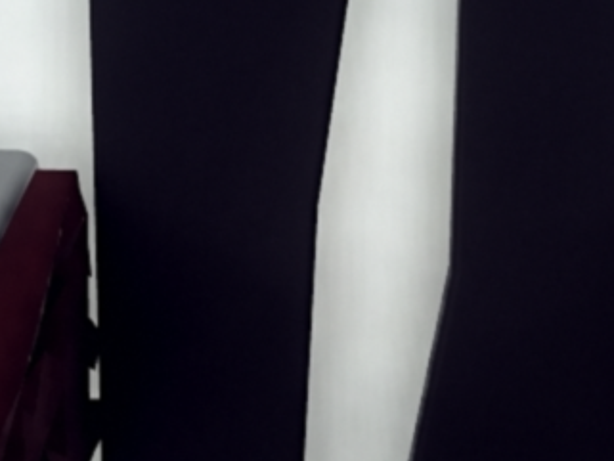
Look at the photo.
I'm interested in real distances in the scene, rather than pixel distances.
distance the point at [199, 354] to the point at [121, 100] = 14 millimeters
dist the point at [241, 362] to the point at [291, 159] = 11 millimeters
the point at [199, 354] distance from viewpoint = 71 millimeters
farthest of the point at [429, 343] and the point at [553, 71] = the point at [429, 343]
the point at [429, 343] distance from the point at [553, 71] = 36 millimeters
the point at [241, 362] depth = 71 millimeters
